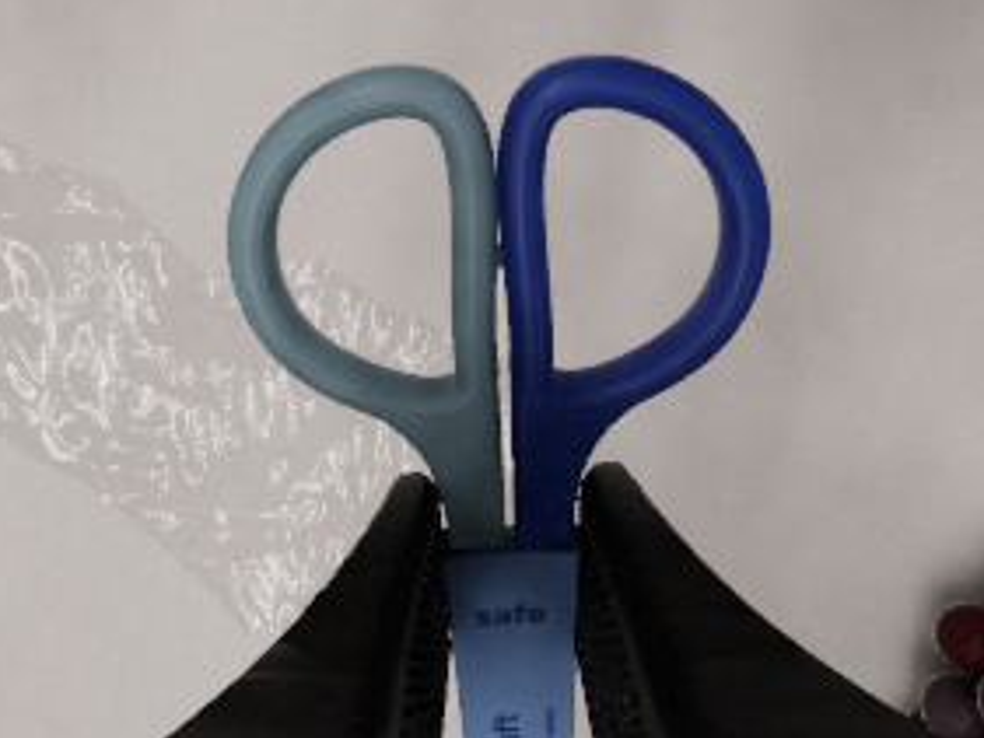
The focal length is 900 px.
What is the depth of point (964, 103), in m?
0.228
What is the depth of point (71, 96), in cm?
22.6
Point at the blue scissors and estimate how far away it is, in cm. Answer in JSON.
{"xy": [442, 438], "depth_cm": 10.3}
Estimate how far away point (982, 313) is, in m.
0.241
